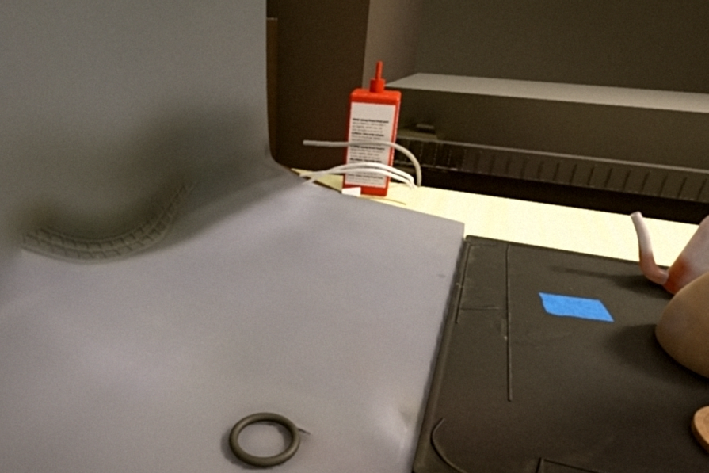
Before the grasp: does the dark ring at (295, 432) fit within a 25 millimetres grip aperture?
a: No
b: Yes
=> a
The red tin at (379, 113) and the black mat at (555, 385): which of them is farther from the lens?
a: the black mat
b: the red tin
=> b
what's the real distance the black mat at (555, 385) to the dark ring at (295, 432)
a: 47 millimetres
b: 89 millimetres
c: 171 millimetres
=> c
